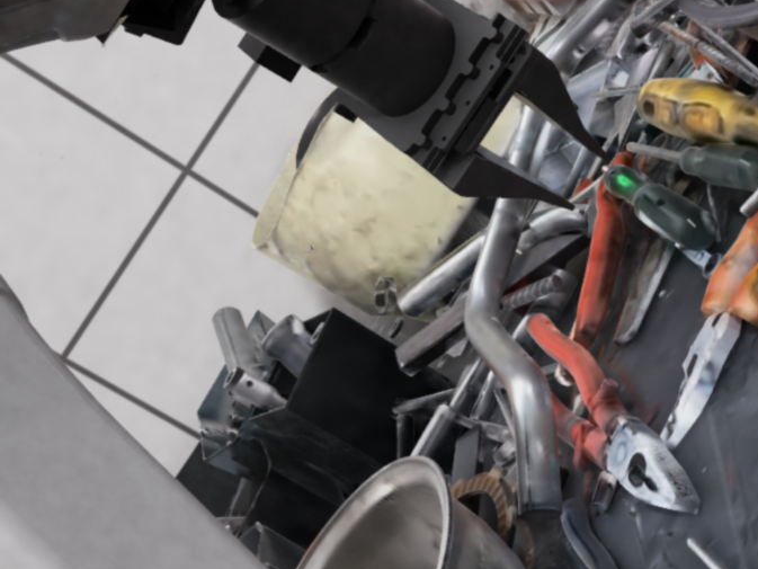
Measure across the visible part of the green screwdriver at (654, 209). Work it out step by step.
Physical span ≈ 2.4 cm
Edges: (646, 225), (667, 188)
Span in the image = √((667 - 646)² + (225 - 188)²) = 43 px
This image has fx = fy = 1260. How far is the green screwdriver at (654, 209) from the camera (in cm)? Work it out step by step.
Distance = focal length · physical span / span in the image = 1260 · 2.4 / 43 = 70.3 cm
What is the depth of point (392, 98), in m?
0.596
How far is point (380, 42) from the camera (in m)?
0.570
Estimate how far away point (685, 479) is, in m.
0.562
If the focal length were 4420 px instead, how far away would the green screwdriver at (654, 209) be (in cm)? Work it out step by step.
Distance = focal length · physical span / span in the image = 4420 · 2.4 / 43 = 246.7 cm
